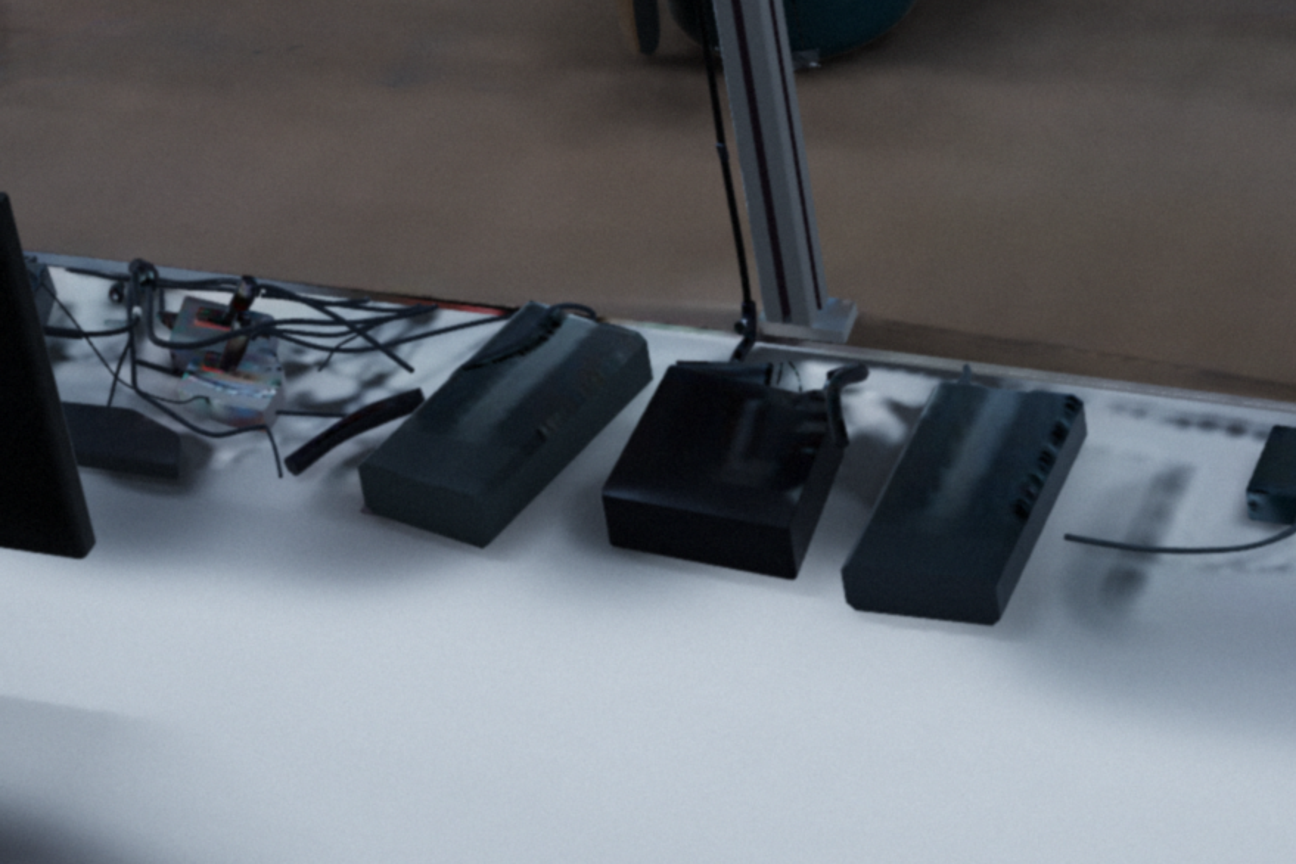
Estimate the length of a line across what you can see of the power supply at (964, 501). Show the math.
Physical span ≈ 12.8 cm
Edge pixels: (892, 467), (1039, 536)
Span in pixels = √((1039 - 892)² + (536 - 467)²) = 162 px
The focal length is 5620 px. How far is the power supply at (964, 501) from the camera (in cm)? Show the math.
Depth = focal length · physical span / span in pixels = 5620 · 12.8 / 162 = 444.0 cm
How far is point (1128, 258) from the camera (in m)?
4.534
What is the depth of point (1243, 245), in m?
4.527
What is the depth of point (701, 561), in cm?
428.6
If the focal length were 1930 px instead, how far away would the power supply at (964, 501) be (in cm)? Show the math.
Depth = focal length · physical span / span in pixels = 1930 · 12.8 / 162 = 152.5 cm
